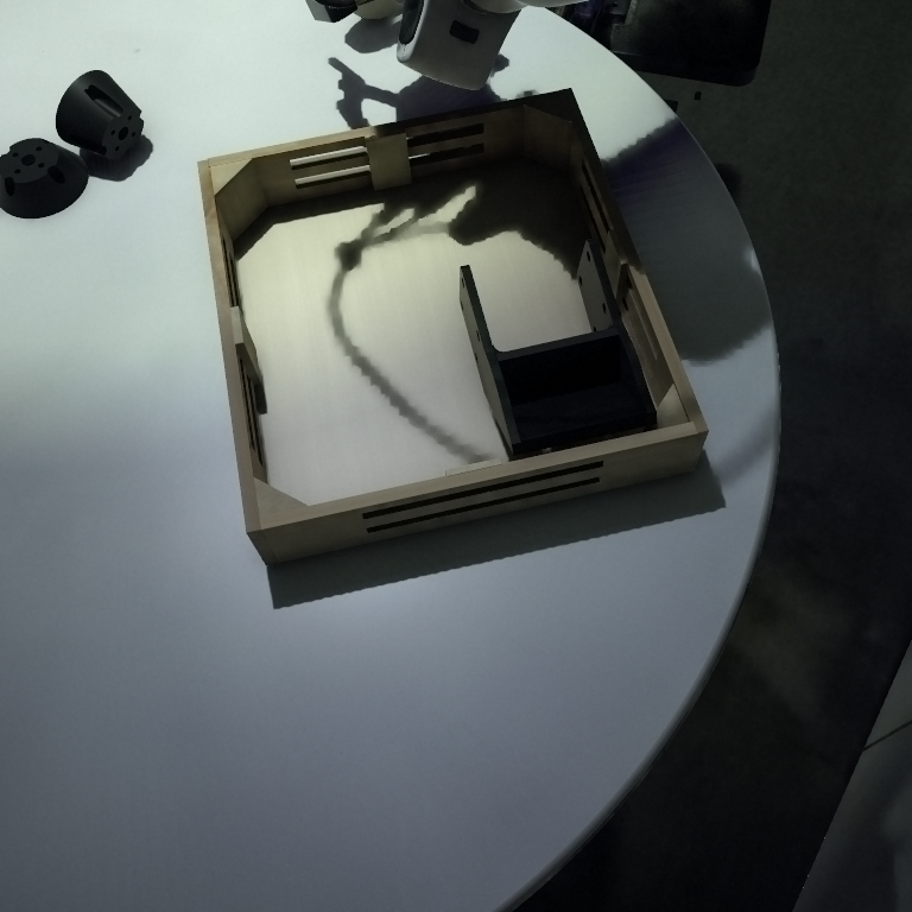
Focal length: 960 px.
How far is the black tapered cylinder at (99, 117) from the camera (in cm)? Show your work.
True size ≈ 5.7 cm
Endpoints: (73, 144), (125, 92)
Apparent size = √((125 − 73)² + (144 − 92)²) = 74 px
Distance = focal length × true size / apparent size = 960 × 5.7 / 74 = 73.9 cm
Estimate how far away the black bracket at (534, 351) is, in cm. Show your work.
True size ≈ 9.9 cm
Endpoints: (477, 367), (625, 326)
Apparent size = √((625 − 477)² + (367 − 326)²) = 154 px
Distance = focal length × true size / apparent size = 960 × 9.9 / 154 = 61.7 cm
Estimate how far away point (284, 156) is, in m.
0.69
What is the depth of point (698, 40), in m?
1.01
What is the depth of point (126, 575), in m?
0.60
